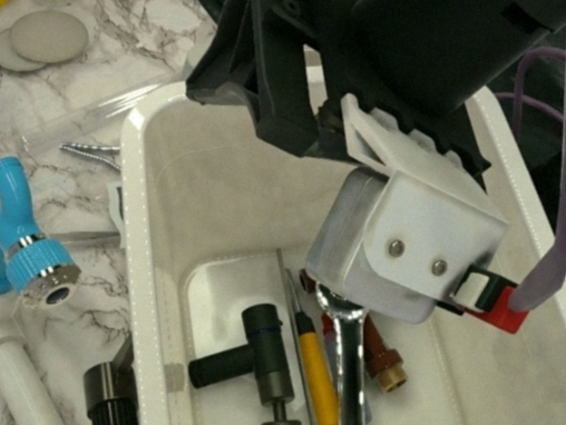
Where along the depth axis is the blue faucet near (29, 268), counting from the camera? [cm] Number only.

52.1

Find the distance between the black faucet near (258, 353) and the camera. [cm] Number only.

58.7

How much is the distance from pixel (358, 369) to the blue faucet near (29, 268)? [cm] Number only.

22.5

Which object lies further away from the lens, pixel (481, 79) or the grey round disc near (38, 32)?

grey round disc near (38, 32)

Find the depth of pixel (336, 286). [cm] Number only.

27.4

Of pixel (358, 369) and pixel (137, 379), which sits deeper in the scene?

pixel (358, 369)

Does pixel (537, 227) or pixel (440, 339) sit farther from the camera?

pixel (440, 339)

